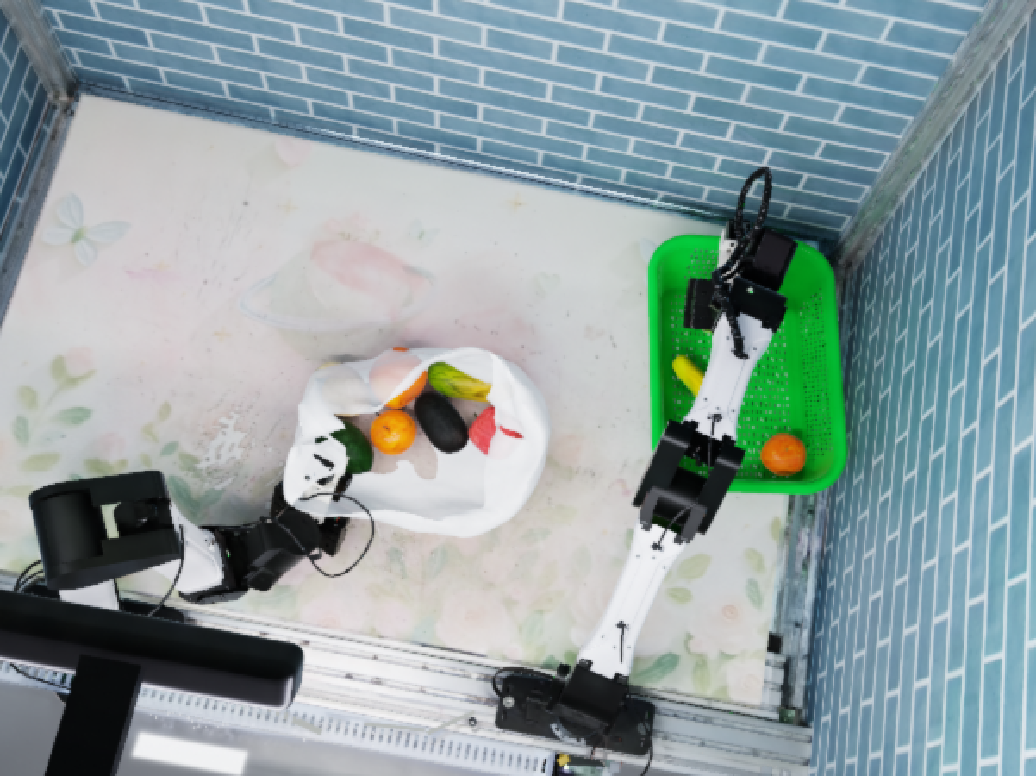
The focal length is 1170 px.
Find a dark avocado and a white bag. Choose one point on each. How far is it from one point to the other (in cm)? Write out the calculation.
Dark avocado: pixel (435, 419), depth ≈ 156.8 cm
White bag: pixel (500, 492), depth ≈ 144.3 cm
Difference in the image plane ≈ 13.7 cm
Depth difference = 156.8 − 144.3 = 12.5 cm
Distance = √(difference in the image plane² + depth difference²) = √(13.7² + 12.5²) = 18.5 cm
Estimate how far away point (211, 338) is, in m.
1.62
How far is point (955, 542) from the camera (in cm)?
116.0
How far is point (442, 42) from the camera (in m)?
1.51
